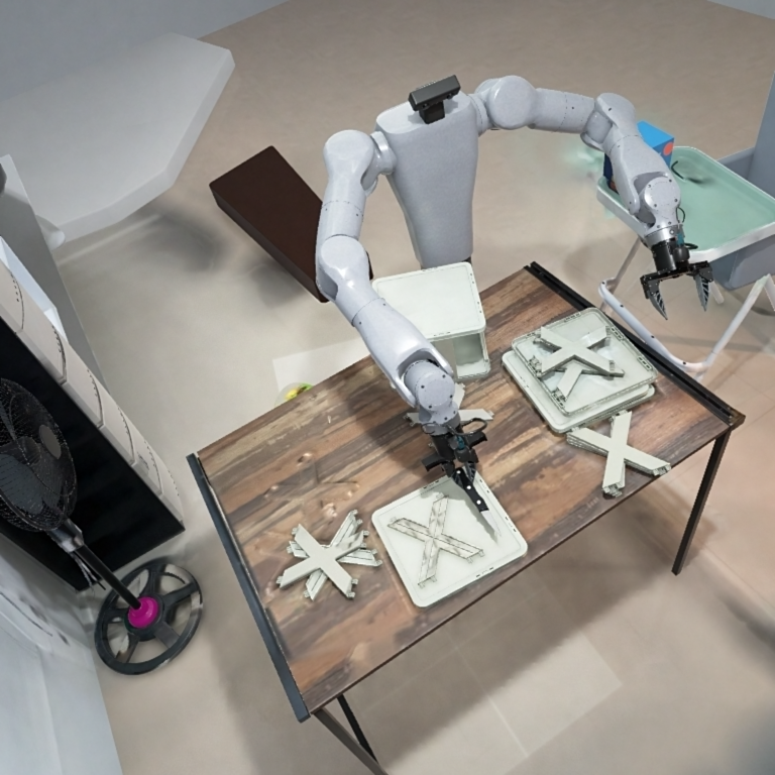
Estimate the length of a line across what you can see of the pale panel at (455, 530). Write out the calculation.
Physical size ≈ 25.4 cm
Opposite edges: (394, 563), (500, 506)
Size in the image = √((500 − 394)² + (563 − 506)²) = 120 px
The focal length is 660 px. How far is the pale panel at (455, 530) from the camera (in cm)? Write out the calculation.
Depth = focal length × physical size / size in the image = 660 × 25.4 / 120 = 139.7 cm
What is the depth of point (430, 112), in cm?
142.5
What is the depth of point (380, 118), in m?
1.49
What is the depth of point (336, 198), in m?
1.40
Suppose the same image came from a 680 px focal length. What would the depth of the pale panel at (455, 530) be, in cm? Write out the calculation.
Depth = focal length × physical size / size in the image = 680 × 25.4 / 120 = 143.9 cm
